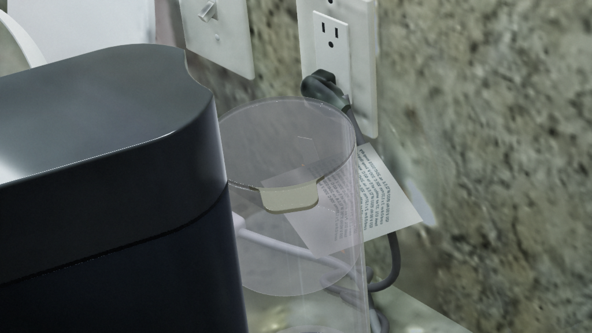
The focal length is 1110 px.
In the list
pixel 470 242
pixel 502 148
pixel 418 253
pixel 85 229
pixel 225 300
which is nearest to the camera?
pixel 85 229

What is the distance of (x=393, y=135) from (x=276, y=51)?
12.0 centimetres

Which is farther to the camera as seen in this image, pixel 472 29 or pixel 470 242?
pixel 470 242

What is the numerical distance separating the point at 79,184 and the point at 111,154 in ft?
0.074

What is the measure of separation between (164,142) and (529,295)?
320mm

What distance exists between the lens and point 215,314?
2.132ft

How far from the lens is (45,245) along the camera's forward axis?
57.2cm

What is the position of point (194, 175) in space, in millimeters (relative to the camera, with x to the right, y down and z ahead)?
(-54, 5, 590)

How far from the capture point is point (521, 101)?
68.2cm

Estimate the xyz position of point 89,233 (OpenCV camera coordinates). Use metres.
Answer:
(-0.107, 0.035, 0.578)

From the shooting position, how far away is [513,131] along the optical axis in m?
0.700

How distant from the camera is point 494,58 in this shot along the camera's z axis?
0.681m

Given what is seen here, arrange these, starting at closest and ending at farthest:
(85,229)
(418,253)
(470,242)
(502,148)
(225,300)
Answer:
1. (85,229)
2. (225,300)
3. (502,148)
4. (470,242)
5. (418,253)

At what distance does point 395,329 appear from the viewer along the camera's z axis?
845mm

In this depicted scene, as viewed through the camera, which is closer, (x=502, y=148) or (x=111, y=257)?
(x=111, y=257)

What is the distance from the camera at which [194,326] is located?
0.643 metres

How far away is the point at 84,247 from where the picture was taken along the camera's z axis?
58.2 centimetres

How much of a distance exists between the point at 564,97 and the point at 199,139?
222mm

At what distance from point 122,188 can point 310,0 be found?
0.849 ft

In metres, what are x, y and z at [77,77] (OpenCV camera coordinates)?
(-0.121, -0.049, 0.615)

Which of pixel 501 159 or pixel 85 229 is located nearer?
pixel 85 229

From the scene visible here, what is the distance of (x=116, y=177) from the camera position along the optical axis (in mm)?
565
